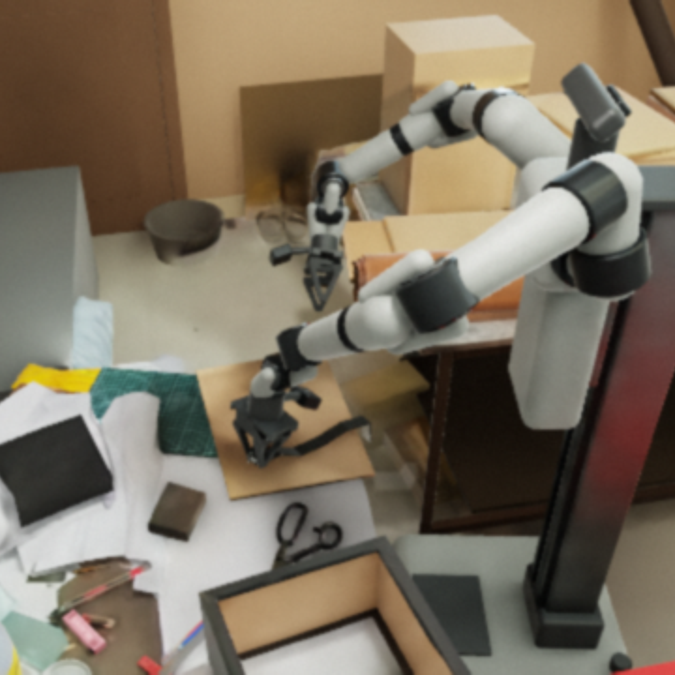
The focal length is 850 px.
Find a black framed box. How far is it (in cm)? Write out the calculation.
Position in the image: (342, 582)
Edges: (200, 604), (427, 604)
Size in pixels = 427 - 200 = 227 px
Physical size ~ 28.6 cm
Depth = focal length * physical size / size in pixels = 850 * 28.6 / 227 = 107.1 cm
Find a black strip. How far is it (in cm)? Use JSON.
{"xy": [340, 430], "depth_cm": 152.5}
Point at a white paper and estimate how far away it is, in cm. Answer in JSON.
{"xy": [137, 456], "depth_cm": 147.5}
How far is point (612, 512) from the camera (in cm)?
155.6
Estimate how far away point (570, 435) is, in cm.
155.1
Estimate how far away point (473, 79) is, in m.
1.92
